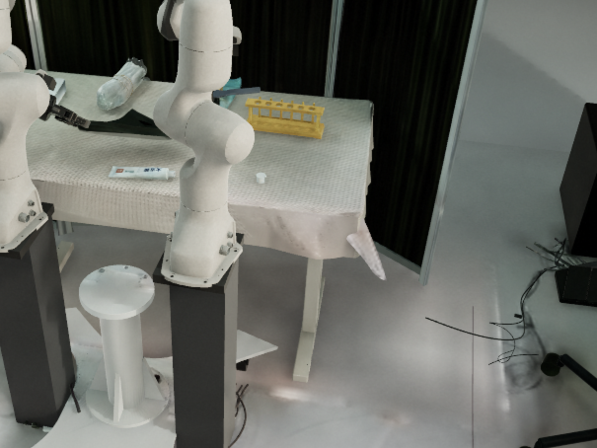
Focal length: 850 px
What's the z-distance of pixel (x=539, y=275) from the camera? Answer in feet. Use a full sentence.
In this image, the depth of pixel (x=539, y=275) is roughly 10.5 feet.
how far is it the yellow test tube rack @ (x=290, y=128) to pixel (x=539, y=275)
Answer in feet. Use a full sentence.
The distance separating the yellow test tube rack @ (x=290, y=128) and pixel (x=539, y=275) is roughly 4.1 feet.
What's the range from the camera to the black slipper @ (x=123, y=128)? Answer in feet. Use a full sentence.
From the look of it, the black slipper @ (x=123, y=128) is 7.6 feet from the camera.
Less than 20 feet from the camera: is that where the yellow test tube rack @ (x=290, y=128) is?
Yes
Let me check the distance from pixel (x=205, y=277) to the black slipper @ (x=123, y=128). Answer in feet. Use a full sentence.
The distance separating pixel (x=205, y=277) and the black slipper @ (x=123, y=128) is roughly 1.9 feet.
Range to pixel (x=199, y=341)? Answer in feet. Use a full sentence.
Looking through the camera, pixel (x=199, y=341) is about 7.1 feet away.
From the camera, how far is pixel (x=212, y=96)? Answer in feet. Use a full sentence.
Along the camera's viewing axis, pixel (x=212, y=96) is 7.7 feet out.
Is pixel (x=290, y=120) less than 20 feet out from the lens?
Yes
